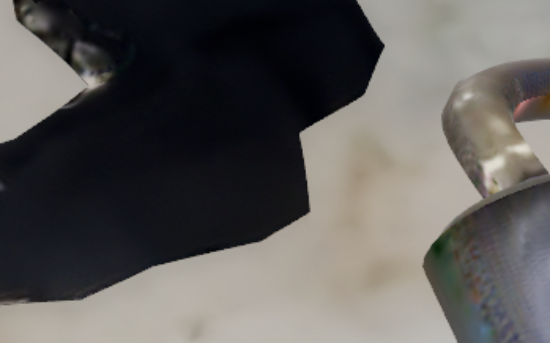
**Question:** Quick one: depth of the point at [141, 46]?
**Answer:** That's 1.90 metres.

**Question:** At what distance from the camera does the point at [196, 235] appear?
**Answer:** About 1.85 metres from the camera.

**Question:** Camera-to-point at [199, 214] range?
**Answer:** It's roughly 1.85 metres from the lens.

**Question:** Tell me how much more distant the point at [0, 170] is than the point at [539, 172].
**Answer:** About 0.66 metres.

**Question:** Taking depth into account, what's the distance between the point at [199, 214] and the point at [227, 0]?
**Answer:** ~0.11 metres

**Question:** Tell me the distance between the point at [159, 101] and the point at [141, 46].
**Answer:** 0.03 metres

**Question:** Could you estimate how far the point at [227, 0] is from the camera?
**Answer:** About 1.92 metres from the camera.

